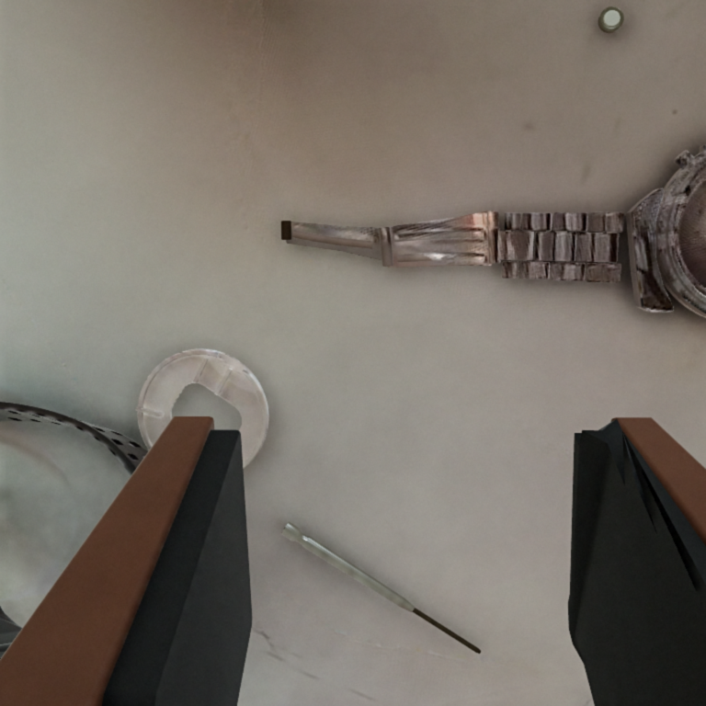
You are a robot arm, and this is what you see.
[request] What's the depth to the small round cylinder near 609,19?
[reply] Around 192 mm
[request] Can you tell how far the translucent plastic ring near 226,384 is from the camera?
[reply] Around 218 mm
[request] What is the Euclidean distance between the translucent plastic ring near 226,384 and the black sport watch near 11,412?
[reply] Around 64 mm
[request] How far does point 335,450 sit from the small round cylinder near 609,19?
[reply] Around 142 mm
